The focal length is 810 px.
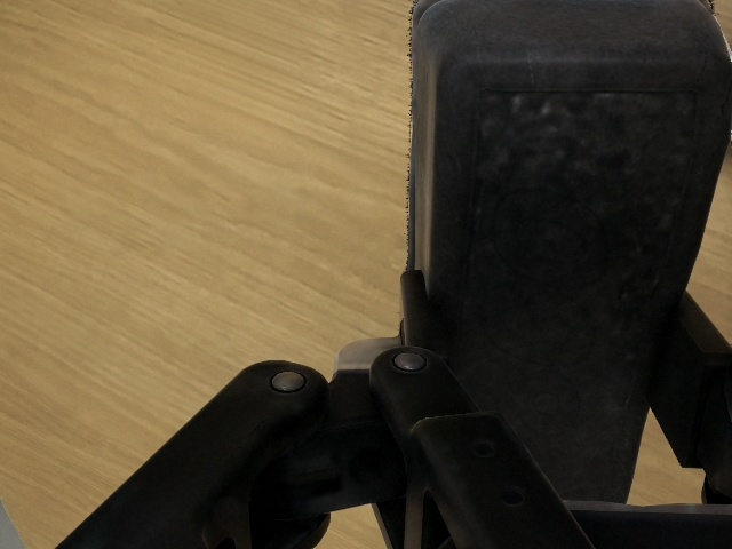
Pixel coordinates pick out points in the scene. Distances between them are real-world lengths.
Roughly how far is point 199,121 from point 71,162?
0.293 feet

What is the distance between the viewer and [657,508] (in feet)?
0.32

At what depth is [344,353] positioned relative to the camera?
0.14m

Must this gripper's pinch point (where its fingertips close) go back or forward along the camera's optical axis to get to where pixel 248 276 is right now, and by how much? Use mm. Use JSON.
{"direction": "forward", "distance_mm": 261}

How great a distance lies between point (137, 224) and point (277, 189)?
9.1 cm

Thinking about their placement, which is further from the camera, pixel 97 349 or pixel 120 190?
pixel 97 349

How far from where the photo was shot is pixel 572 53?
121mm

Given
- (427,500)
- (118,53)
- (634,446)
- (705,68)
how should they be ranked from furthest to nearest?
(118,53) → (634,446) → (705,68) → (427,500)

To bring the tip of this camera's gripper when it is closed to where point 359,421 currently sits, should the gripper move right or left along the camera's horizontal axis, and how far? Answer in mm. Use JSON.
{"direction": "left", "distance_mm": 36}

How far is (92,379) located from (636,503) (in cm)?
31.5

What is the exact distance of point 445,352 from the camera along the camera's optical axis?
0.13m

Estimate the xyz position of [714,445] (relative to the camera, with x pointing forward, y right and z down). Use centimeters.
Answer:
(12.8, 5.5, 2.7)

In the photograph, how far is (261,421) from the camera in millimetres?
108

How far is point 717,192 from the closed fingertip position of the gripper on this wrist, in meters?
0.21

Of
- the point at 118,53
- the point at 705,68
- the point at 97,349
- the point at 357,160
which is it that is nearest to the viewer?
the point at 705,68

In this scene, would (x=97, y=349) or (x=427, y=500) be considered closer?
(x=427, y=500)

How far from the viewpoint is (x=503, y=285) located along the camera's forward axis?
5.70 inches

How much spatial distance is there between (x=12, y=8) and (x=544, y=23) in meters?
0.41

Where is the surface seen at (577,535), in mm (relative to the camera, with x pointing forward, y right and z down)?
(81, 21, 26)

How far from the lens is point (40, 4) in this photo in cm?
44.1

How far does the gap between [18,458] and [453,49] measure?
0.49 metres

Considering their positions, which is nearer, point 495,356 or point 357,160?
point 495,356

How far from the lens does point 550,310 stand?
0.15 meters

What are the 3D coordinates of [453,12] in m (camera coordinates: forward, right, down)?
(0.134, 0.015, -0.044)

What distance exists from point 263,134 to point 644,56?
306mm

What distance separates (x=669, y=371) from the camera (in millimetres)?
147

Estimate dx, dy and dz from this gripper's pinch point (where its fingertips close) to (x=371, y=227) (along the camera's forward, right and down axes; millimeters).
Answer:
(229, -33, -31)
